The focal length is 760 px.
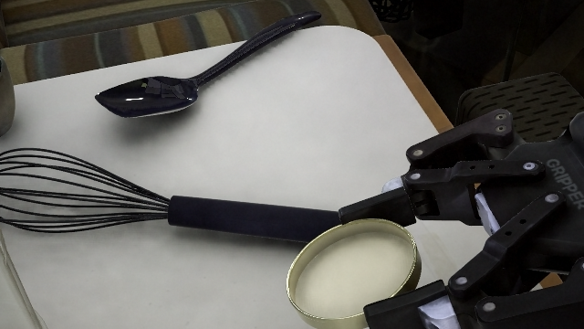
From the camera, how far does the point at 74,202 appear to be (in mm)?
549

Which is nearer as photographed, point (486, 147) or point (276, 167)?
point (486, 147)

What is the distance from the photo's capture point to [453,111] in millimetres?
1133

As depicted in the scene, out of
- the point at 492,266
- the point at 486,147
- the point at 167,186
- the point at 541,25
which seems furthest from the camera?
the point at 541,25

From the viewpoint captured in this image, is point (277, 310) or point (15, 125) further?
point (15, 125)

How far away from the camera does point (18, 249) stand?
0.52m

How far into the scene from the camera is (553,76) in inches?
28.71

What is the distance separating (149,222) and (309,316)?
21.7cm

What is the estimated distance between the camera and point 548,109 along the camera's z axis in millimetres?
694

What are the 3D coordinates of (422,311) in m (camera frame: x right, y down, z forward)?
(0.056, 0.063, 0.328)

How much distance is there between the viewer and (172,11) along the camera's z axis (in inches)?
45.75

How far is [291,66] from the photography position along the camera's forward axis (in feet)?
2.17

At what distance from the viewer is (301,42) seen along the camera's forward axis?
685 mm

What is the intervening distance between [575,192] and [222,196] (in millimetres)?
273

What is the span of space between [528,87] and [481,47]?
41.0 centimetres

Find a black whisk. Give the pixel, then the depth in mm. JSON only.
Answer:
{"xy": [233, 213], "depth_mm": 506}

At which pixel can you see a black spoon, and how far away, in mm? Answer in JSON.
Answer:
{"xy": [119, 101], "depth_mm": 596}

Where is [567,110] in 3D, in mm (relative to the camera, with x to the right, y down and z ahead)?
(252, -50, 693)

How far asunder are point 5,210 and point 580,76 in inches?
40.55
